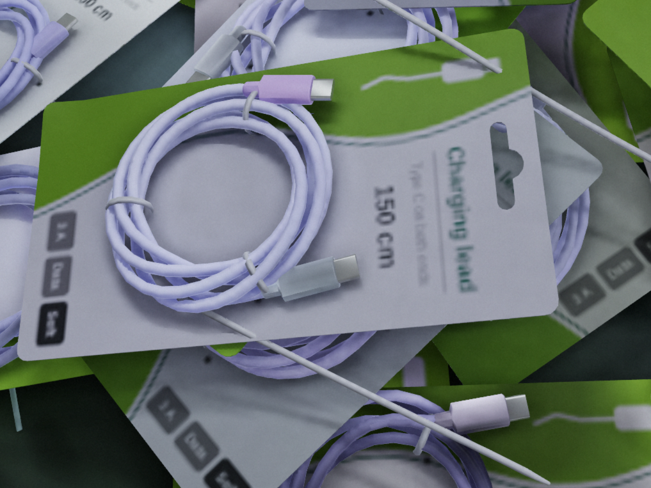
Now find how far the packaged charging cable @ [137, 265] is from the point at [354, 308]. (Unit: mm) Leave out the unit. 73
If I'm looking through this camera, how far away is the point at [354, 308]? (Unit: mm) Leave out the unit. 249
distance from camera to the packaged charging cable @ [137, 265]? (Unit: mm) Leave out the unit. 261
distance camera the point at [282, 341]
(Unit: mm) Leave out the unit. 265
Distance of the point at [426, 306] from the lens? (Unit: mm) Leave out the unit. 243
